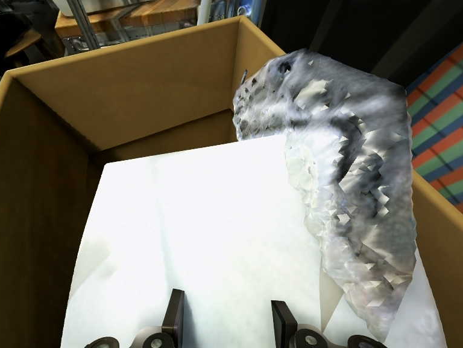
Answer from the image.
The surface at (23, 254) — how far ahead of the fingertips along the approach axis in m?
0.017 m

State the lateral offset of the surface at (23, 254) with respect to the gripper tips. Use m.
left by 0.137 m

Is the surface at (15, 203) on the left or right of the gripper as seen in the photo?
left

